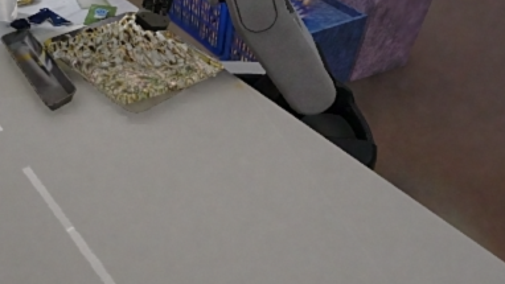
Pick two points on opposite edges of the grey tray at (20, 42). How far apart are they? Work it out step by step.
Actual size ≈ 6.2 cm
Opposite edges: (25, 76), (51, 57)
Size in pixels = √((51 - 25)² + (76 - 57)²) = 32 px
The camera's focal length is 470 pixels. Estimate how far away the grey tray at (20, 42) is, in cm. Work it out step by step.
Distance = focal length × actual size / size in pixels = 470 × 6.2 / 32 = 91.1 cm
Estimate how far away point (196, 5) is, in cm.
253.6
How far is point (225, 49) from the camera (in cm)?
241.6
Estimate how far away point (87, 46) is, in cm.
95.2
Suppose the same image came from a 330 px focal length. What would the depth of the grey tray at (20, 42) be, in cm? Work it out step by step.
Distance = focal length × actual size / size in pixels = 330 × 6.2 / 32 = 63.9 cm
